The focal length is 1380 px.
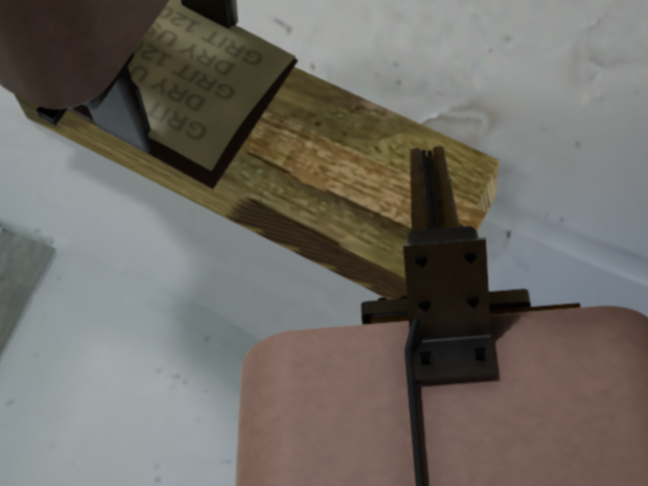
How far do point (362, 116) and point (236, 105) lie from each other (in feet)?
0.198

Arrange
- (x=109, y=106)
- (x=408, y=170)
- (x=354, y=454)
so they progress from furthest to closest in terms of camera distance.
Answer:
(x=408, y=170) → (x=109, y=106) → (x=354, y=454)

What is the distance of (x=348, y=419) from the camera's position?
44.7 centimetres

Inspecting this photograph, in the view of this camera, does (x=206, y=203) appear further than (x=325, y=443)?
Yes

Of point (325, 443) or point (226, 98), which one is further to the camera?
point (226, 98)

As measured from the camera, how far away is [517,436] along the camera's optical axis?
17.18 inches

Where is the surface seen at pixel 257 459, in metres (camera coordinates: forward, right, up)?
(0.444, -0.021, -0.069)

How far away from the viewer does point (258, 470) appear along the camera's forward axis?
44.1 cm

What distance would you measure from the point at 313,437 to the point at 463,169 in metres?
0.185

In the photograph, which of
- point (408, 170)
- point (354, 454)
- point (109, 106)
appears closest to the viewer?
point (354, 454)

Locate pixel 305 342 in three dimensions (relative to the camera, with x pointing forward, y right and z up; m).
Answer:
(0.473, -0.006, -0.034)

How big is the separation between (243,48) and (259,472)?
0.725 ft

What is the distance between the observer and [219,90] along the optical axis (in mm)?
580

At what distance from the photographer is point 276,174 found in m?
0.595

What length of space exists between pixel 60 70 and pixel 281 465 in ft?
0.479

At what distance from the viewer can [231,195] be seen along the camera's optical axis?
0.597 metres

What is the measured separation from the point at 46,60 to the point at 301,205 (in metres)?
0.172

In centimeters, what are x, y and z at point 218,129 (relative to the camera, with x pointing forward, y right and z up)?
(57.0, -4.4, 4.7)

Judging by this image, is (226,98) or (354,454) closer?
(354,454)

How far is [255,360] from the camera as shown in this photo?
47.6 cm

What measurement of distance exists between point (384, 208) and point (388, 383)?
0.139 metres

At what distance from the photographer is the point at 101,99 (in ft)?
1.617

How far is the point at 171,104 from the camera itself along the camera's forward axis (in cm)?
57.5
